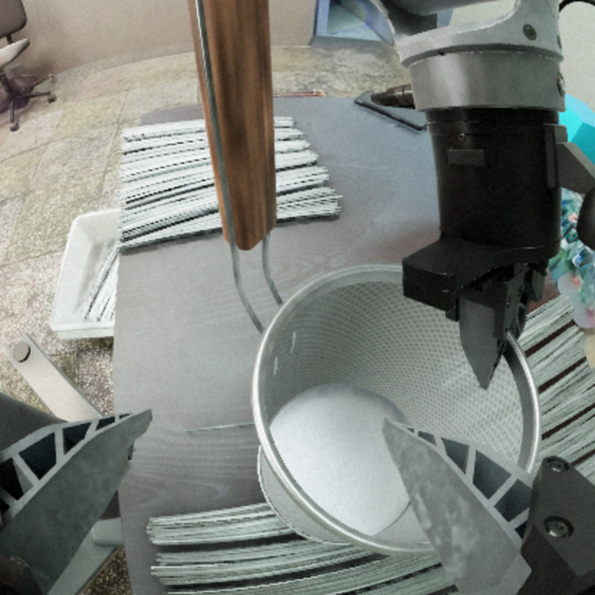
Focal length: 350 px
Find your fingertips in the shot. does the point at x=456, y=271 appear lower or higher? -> higher
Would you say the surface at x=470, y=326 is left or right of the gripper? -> right
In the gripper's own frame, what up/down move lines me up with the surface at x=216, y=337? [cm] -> 4.1 down
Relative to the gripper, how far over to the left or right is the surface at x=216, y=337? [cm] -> 6.8 left
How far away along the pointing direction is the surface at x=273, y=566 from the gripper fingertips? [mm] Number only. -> 124
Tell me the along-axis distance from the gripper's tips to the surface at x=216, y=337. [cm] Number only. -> 28.8
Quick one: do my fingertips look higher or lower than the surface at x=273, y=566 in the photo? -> higher
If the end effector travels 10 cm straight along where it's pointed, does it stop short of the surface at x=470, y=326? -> no
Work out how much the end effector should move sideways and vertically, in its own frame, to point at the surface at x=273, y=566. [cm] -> 0.3 right and 23.4 down
